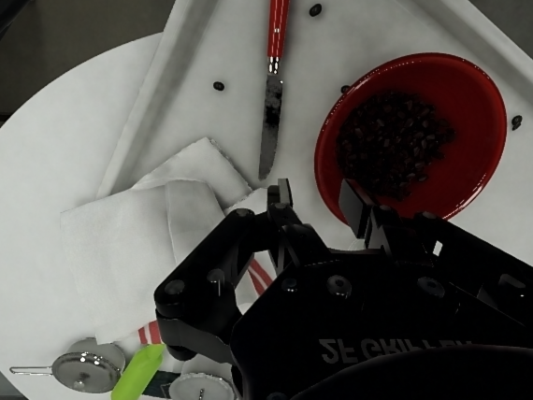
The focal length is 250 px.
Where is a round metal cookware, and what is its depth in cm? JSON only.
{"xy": [78, 369], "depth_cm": 37.4}
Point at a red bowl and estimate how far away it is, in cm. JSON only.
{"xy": [477, 132], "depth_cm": 22.6}
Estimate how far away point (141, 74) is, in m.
0.249
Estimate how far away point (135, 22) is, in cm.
85.7
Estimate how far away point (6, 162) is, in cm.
28.4
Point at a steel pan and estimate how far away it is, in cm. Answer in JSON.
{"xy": [117, 364], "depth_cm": 39.0}
